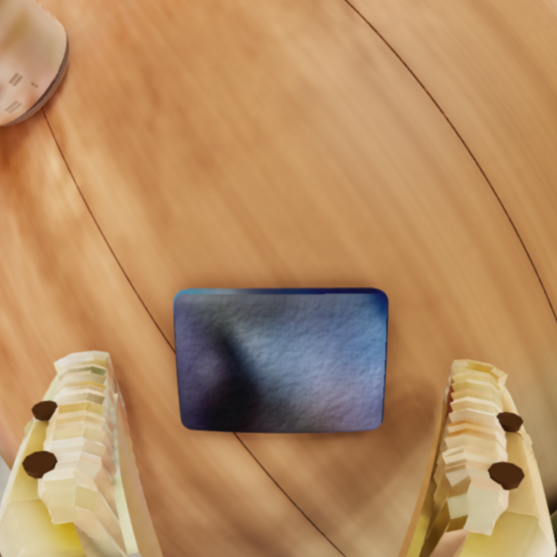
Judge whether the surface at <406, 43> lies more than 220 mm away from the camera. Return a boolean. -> False
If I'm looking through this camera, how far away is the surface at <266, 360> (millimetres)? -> 125 mm.
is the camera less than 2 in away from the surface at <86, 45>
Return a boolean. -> False
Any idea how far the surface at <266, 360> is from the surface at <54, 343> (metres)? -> 0.105 m.
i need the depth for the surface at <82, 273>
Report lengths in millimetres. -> 144 mm.
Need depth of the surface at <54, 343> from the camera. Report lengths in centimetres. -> 14.6 cm.
